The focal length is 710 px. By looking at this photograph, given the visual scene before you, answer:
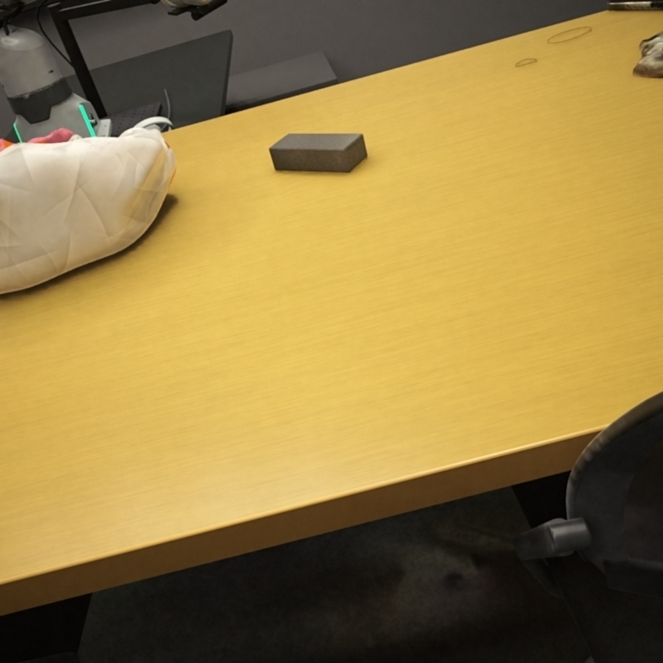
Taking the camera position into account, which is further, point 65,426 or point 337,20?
point 337,20

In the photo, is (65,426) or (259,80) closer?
(65,426)

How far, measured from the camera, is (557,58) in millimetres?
1058

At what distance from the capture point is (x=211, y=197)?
3.054 feet

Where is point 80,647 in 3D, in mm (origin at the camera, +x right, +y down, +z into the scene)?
(-573, 722, 1624)

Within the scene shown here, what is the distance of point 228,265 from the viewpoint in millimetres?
764

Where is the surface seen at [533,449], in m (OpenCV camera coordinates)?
(0.131, 0.077, 0.462)

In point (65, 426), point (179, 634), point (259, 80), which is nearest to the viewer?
point (65, 426)

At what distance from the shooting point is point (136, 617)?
165.5cm

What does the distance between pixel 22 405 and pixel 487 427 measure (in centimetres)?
41.3

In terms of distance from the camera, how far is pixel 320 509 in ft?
1.537

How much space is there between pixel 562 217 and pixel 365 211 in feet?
0.710

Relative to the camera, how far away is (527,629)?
141.2cm

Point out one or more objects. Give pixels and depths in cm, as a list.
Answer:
- dark gray eraser (316, 152): 89.7 cm

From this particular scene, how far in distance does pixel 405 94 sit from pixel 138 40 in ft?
6.061

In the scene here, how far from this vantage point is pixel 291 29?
2.636m

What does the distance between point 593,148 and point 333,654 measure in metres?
1.138

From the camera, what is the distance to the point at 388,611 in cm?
151.5
